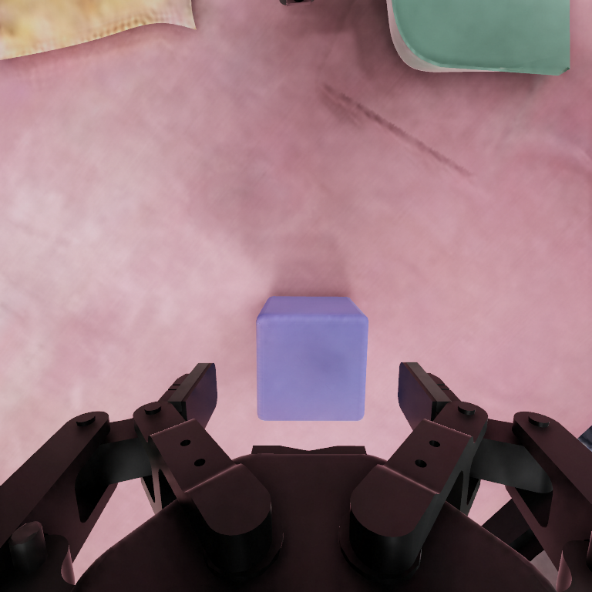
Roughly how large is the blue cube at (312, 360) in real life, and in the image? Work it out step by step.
Physical span: about 8.6 cm
Edges: (312, 296), (312, 420)
Span in pixels = 420 - 296 = 124 px
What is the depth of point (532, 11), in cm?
21.5
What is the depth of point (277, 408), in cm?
19.9
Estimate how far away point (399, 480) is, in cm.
6.3
